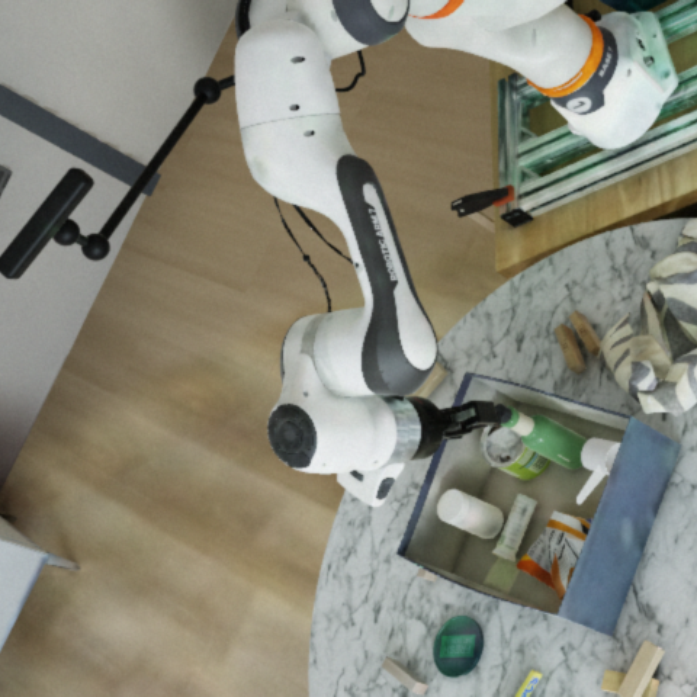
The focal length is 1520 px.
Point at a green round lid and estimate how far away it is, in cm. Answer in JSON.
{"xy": [461, 642], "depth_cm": 208.3}
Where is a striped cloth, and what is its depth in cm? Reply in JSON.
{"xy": [686, 340], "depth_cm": 201.5}
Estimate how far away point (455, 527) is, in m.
2.133
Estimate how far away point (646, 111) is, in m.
2.178
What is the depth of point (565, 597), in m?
1.864
